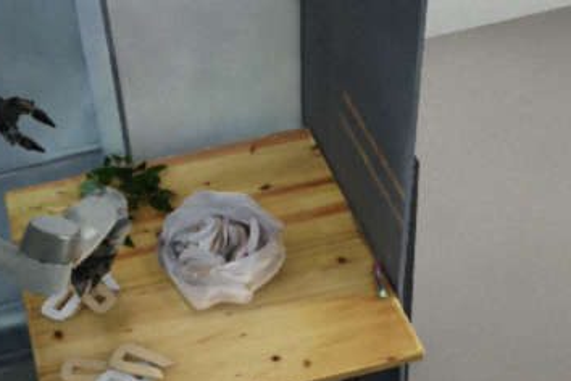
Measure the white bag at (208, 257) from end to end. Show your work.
True size ≈ 26.5 cm
Edge pixels: (179, 287), (260, 206)
Apparent size = √((260 − 179)² + (287 − 206)²) = 115 px
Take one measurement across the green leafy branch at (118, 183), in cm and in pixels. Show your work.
True size ≈ 21.4 cm
Edge pixels: (89, 180), (172, 190)
Apparent size = √((172 − 89)² + (190 − 180)²) = 84 px
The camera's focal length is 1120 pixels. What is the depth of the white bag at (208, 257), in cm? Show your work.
Depth = focal length × true size ÷ apparent size = 1120 × 26.5 ÷ 115 = 258.1 cm
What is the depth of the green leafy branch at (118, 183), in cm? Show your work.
Depth = focal length × true size ÷ apparent size = 1120 × 21.4 ÷ 84 = 285.3 cm
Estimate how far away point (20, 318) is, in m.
3.191
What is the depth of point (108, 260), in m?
2.255
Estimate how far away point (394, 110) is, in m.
2.153
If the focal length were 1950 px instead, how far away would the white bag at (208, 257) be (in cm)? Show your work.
Depth = focal length × true size ÷ apparent size = 1950 × 26.5 ÷ 115 = 449.3 cm
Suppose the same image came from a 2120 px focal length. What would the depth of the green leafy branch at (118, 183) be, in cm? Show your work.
Depth = focal length × true size ÷ apparent size = 2120 × 21.4 ÷ 84 = 540.1 cm
